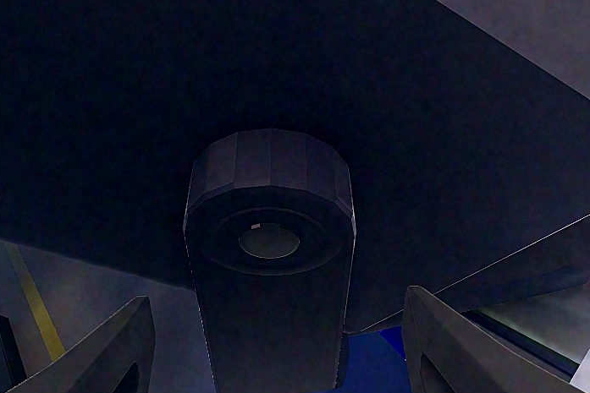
How far ahead along the tool axis is point 116,212 from the TCP? Tell me briefly.
Around 0.5 cm forward.
How much do I need to move up or down, in my own frame, to center the gripper on point 116,212? Tell me briefly.
You need 2.4 cm up.
Find: distance between gripper tips and point 407,251. Tell me briefly.
That's about 3.5 cm.
